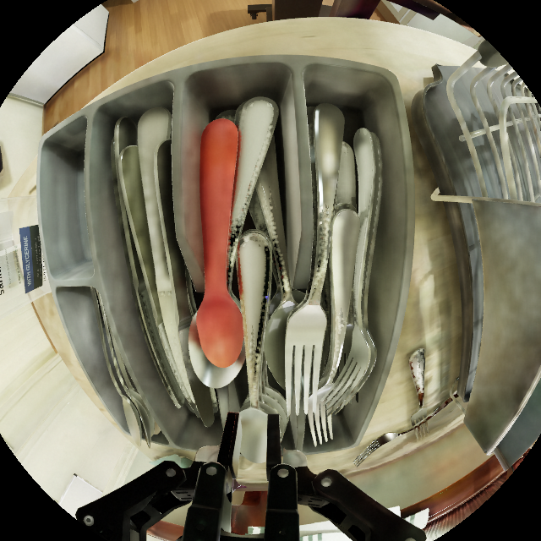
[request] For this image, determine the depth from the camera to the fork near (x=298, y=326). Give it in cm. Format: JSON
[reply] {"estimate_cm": 13.4}
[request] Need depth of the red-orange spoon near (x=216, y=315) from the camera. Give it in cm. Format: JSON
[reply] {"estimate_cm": 13.8}
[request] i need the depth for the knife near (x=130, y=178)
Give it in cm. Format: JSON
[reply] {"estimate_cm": 10.8}
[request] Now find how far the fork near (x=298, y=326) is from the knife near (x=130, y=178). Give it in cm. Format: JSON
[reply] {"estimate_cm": 14.3}
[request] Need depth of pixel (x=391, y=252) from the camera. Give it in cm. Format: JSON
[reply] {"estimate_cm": 11.5}
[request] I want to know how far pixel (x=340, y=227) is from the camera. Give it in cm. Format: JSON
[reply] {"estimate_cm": 11.9}
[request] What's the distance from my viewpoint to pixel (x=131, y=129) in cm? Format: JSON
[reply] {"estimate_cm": 10.7}
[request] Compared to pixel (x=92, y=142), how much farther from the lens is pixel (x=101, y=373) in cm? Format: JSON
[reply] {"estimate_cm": 6.5}
